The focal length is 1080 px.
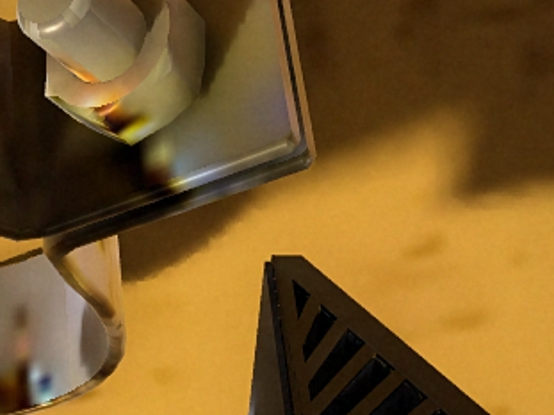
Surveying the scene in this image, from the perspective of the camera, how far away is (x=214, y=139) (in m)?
0.072

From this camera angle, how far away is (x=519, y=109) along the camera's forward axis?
4.75 inches

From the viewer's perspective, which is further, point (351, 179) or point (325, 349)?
point (351, 179)

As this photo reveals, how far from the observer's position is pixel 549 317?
0.140 m

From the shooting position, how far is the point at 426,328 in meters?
0.140

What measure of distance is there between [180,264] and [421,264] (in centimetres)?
2.9

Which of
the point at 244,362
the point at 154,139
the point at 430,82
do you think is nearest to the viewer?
the point at 154,139

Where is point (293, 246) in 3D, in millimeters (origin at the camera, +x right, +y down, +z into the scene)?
(2, 5, 130)

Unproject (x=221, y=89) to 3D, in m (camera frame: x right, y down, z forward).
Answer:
(-0.004, -0.008, 0.073)

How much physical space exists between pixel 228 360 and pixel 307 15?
50mm

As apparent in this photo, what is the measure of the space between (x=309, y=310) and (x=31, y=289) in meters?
0.047

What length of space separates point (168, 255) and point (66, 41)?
0.064 meters

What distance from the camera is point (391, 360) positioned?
3.29 inches

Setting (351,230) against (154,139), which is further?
(351,230)

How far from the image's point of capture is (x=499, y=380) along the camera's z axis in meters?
0.147

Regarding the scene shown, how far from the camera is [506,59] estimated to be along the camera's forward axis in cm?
11.7

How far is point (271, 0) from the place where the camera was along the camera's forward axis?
0.075 meters
